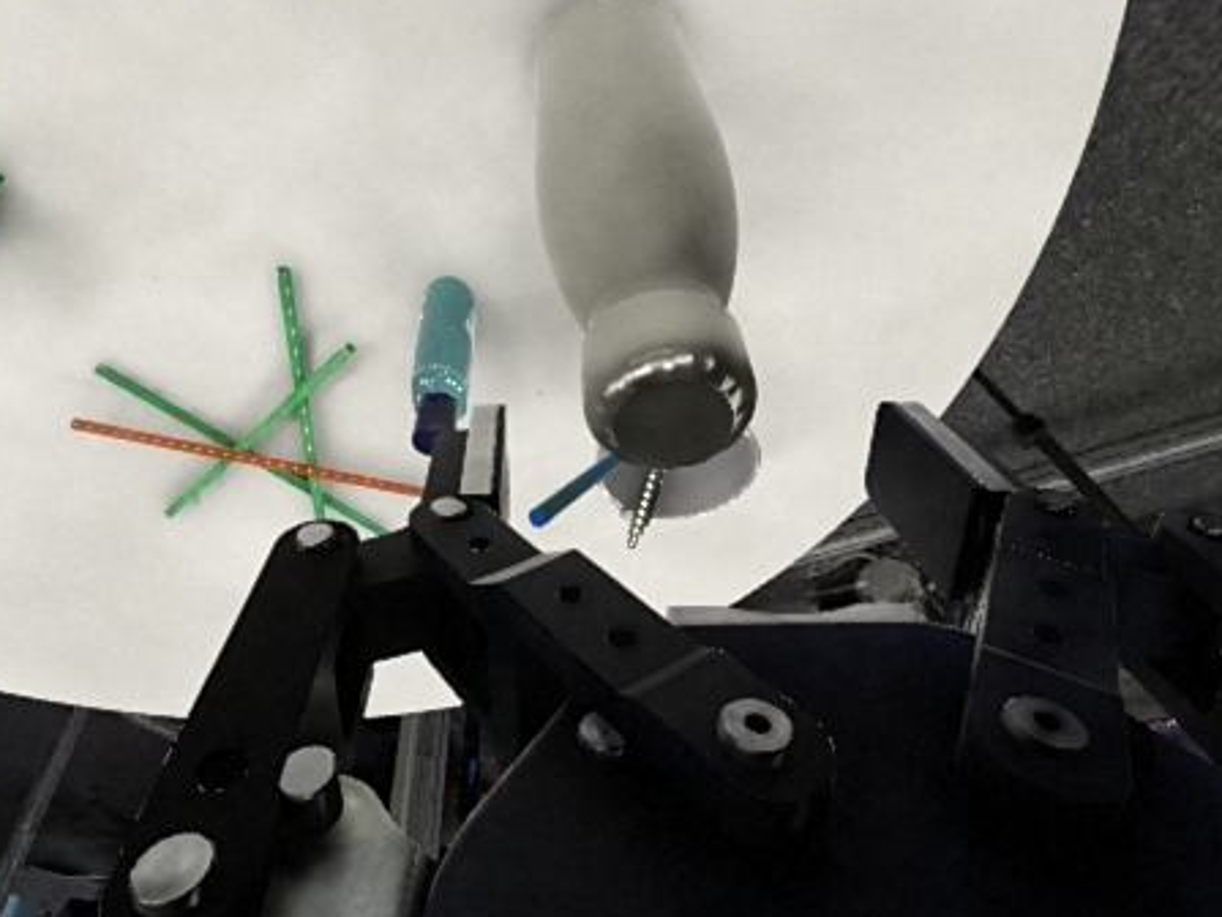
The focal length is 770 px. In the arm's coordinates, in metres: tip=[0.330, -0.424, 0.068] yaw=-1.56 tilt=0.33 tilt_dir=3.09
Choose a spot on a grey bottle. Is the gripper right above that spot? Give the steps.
Grey bottle: at (626, 225)
Where the gripper would land: (668, 376)
Gap right in the picture ≈ -0.006 m
Gap up in the picture ≈ 0.008 m
Picture right, in the arm's axes = (cos(yaw), sin(yaw)) = (cos(-1.56), sin(-1.56)) = (0.011, -1.000)
Picture up, in the arm's axes = (-sin(yaw), cos(yaw)) = (1.000, 0.011)
Move = gap right * picture right + gap up * picture up = -0.006 * (0.011, -1.000) + 0.008 * (1.000, 0.011) = (0.008, 0.006) m
New position = tip + move = (0.330, -0.424) + (0.008, 0.006) = (0.338, -0.418) m
Length of the move = sqrt(0.008^2 + 0.006^2) = 0.010 m
Lined up (within 0.02 m)? 0.010 < 0.02, so yes
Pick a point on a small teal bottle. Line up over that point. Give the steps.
Small teal bottle: at (451, 367)
Where the gripper would land: (668, 376)
Gap right in the picture ≈ -0.077 m
Gap up in the picture ≈ -0.144 m
Picture right, in the arm's axes = (cos(yaw), sin(yaw)) = (cos(-1.56), sin(-1.56)) = (0.011, -1.000)
Picture up, in the arm's axes = (-sin(yaw), cos(yaw)) = (1.000, 0.011)
Move = gap right * picture right + gap up * picture up = -0.077 * (0.011, -1.000) + (-0.144) * (1.000, 0.011) = (-0.145, 0.075) m
New position = tip + move = (0.330, -0.424) + (-0.145, 0.075) = (0.185, -0.349) m
Length of the move = sqrt((-0.145)^2 + 0.075^2) = 0.163 m
Lined up before moving (within 0.02 m)? 0.163 >= 0.02, so no
